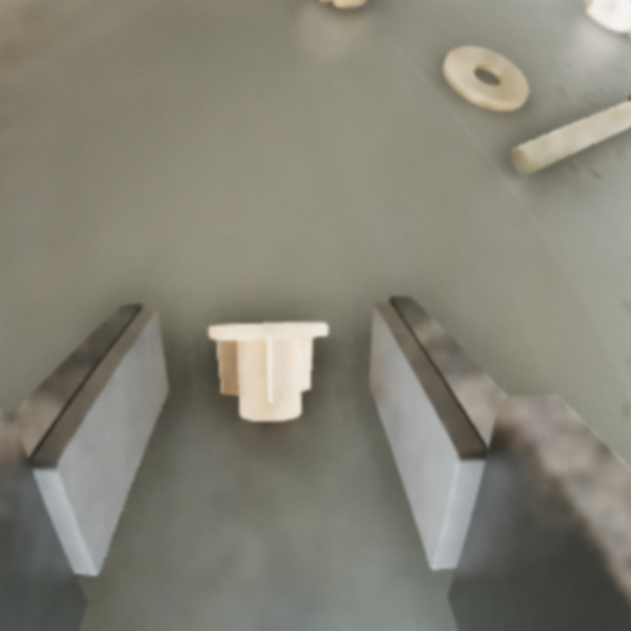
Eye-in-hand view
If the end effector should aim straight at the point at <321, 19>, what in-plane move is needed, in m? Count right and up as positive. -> 0.017, 0.084
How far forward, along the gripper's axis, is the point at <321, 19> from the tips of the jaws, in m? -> 0.087
